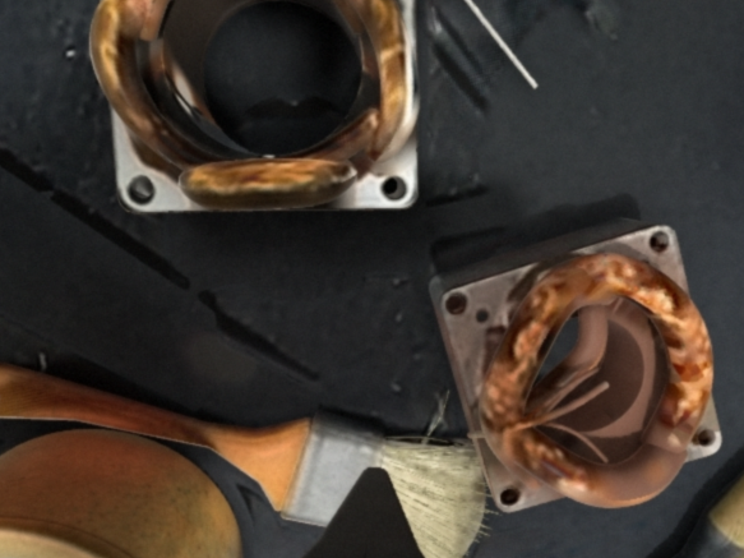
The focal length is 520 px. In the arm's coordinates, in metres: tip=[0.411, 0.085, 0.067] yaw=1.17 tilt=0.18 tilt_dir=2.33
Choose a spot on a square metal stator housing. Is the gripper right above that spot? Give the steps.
Square metal stator housing: pixel (146, 69)
Where the gripper would land: (370, 358)
Offset right in the picture ≈ -0.064 m
Offset up in the picture ≈ 0.089 m
Picture right, in the arm's axes = (cos(yaw), sin(yaw)) = (cos(1.17), sin(1.17)) = (0.390, 0.921)
Picture up, in the arm's axes = (-sin(yaw), cos(yaw)) = (-0.921, 0.390)
Move = offset right × picture right + offset up × picture up = -0.064 × (0.390, 0.921) + 0.089 × (-0.921, 0.390) = (-0.107, -0.024) m
Goal = tip + move = (0.411, 0.085) + (-0.107, -0.024) = (0.304, 0.061) m
Distance to move = √((-0.107)² + (-0.024)²) = 0.110 m
Lined up (within 0.02 m)? 0.110 ≥ 0.02, so no
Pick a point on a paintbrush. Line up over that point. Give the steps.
Paintbrush: pixel (299, 464)
Where the gripper would land: (370, 358)
Offset right in the picture ≈ -0.023 m
Offset up in the picture ≈ -0.035 m
Picture right, in the arm's axes = (cos(yaw), sin(yaw)) = (cos(1.17), sin(1.17)) = (0.390, 0.921)
Picture up, in the arm's axes = (-sin(yaw), cos(yaw)) = (-0.921, 0.390)
Move = offset right × picture right + offset up × picture up = -0.023 × (0.390, 0.921) + (-0.035) × (-0.921, 0.390) = (0.023, -0.035) m
Goal = tip + move = (0.411, 0.085) + (0.023, -0.035) = (0.434, 0.050) m
Distance to move = √(0.023² + (-0.035)²) = 0.042 m
Already lined up (within 0.02 m)? 0.042 ≥ 0.02, so no
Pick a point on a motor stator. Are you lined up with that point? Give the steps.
Motor stator: pixel (660, 424)
Where the gripper would land: (370, 358)
Offset right in the picture ≈ 0.088 m
Offset up in the picture ≈ -0.002 m
Picture right, in the arm's axes = (cos(yaw), sin(yaw)) = (cos(1.17), sin(1.17)) = (0.390, 0.921)
Picture up, in the arm's axes = (-sin(yaw), cos(yaw)) = (-0.921, 0.390)
Move = offset right × picture right + offset up × picture up = 0.088 × (0.390, 0.921) + (-0.002) × (-0.921, 0.390) = (0.036, 0.080) m
Goal = tip + move = (0.411, 0.085) + (0.036, 0.080) = (0.447, 0.165) m
Distance to move = √(0.036² + 0.080²) = 0.088 m
Lined up (within 0.02 m)? 0.088 ≥ 0.02, so no
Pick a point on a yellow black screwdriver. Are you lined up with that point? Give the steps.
Yellow black screwdriver: pixel (740, 519)
Where the gripper would land: (370, 358)
Offset right in the picture ≈ 0.137 m
Offset up in the picture ≈ -0.046 m
Picture right, in the arm's axes = (cos(yaw), sin(yaw)) = (cos(1.17), sin(1.17)) = (0.390, 0.921)
Picture up, in the arm's axes = (-sin(yaw), cos(yaw)) = (-0.921, 0.390)
Move = offset right × picture right + offset up × picture up = 0.137 × (0.390, 0.921) + (-0.046) × (-0.921, 0.390) = (0.096, 0.108) m
Goal = tip + move = (0.411, 0.085) + (0.096, 0.108) = (0.507, 0.193) m
Distance to move = √(0.096² + 0.108²) = 0.144 m
Lined up (within 0.02 m)? 0.144 ≥ 0.02, so no
